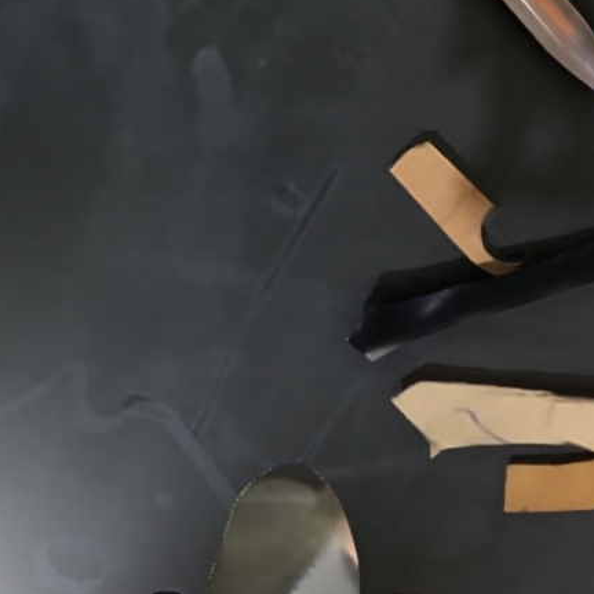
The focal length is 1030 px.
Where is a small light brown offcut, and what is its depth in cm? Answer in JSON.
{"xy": [536, 487], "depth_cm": 22.9}
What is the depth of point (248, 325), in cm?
22.0
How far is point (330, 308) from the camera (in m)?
0.219
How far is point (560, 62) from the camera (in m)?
0.203
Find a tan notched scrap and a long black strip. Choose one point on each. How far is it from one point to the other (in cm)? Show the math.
Tan notched scrap: pixel (465, 200), depth ≈ 21.0 cm
Long black strip: pixel (550, 276), depth ≈ 21.2 cm
Offset in the image plane ≈ 2.4 cm
Depth offset = 21.2 - 21.0 = 0.2 cm
Total distance = sqrt(offset in the image plane^2 + depth offset^2) = sqrt(2.4^2 + 0.2^2) = 2.4 cm
